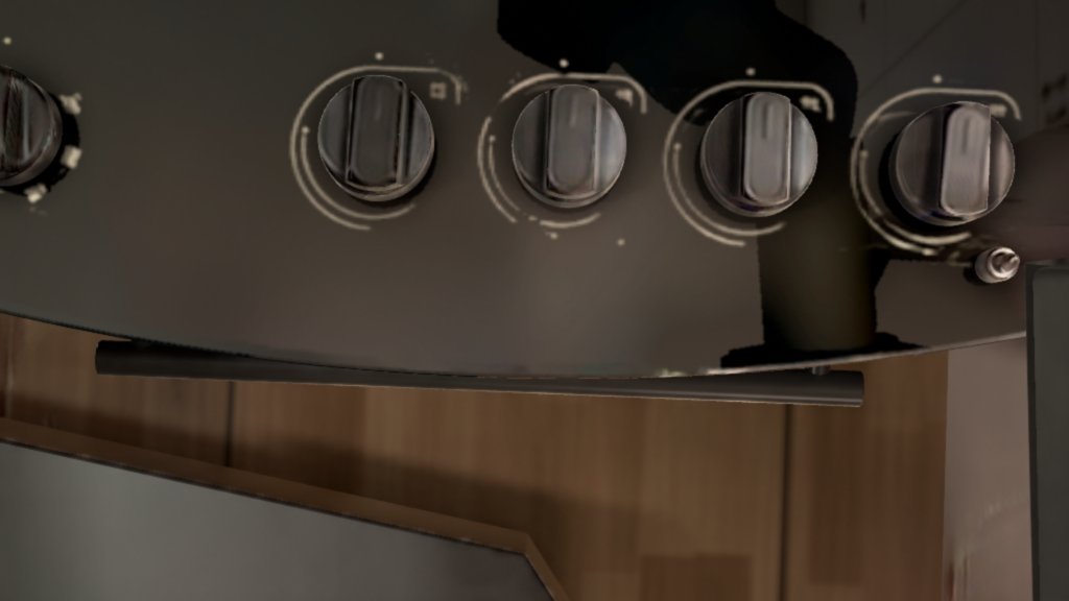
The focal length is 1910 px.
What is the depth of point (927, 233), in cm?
68.4
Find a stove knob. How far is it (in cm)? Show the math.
Position in the image: (570, 162)
Edges: (569, 84), (569, 207)
Size in the image = 207 − 84 = 123 px
Physical size ≈ 4.4 cm
Depth = focal length × physical size / size in the image = 1910 × 4.4 / 123 = 68.3 cm
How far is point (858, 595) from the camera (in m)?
1.528
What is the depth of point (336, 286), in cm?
68.3
